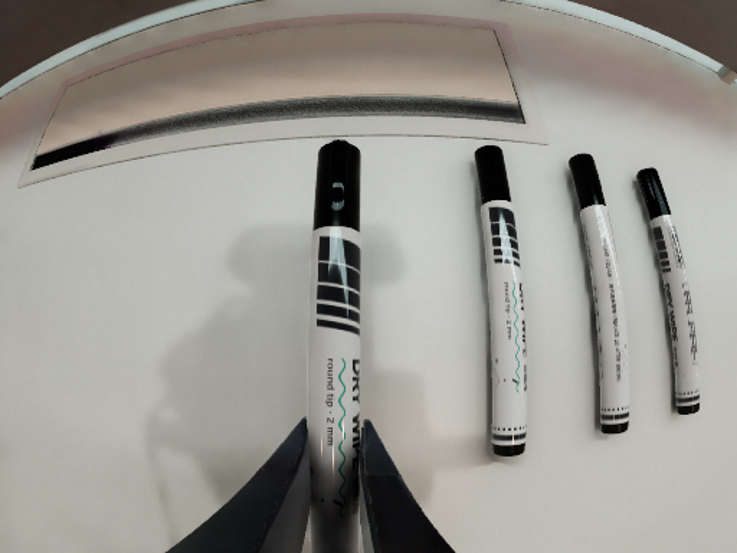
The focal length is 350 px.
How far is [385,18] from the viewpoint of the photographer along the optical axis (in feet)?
0.671

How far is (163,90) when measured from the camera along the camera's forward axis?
19.4cm

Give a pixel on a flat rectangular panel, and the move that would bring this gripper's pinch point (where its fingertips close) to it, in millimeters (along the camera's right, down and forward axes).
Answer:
(210,85), offset (-92, -173, 91)

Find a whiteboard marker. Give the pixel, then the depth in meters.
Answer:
[324, 438], 0.088 meters

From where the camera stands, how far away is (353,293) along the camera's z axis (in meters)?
0.101

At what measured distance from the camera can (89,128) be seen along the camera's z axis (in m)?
0.190

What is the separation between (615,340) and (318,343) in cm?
13.4

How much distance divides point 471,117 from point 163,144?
0.604 feet

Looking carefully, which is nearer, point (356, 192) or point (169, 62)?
point (356, 192)

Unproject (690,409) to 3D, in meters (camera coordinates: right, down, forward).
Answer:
(0.172, 0.071, 0.123)

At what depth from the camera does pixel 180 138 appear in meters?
0.181

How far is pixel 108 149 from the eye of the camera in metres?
0.183

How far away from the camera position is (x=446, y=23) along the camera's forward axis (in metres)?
0.203

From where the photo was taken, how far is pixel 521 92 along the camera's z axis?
0.185m

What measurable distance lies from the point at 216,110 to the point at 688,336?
302 millimetres

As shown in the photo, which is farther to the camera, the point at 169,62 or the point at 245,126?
the point at 169,62

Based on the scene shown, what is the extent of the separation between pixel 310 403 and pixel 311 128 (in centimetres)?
14.4

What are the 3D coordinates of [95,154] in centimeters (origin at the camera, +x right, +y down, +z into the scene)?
(-18.8, -8.4, 18.3)

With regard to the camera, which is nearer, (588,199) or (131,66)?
(588,199)
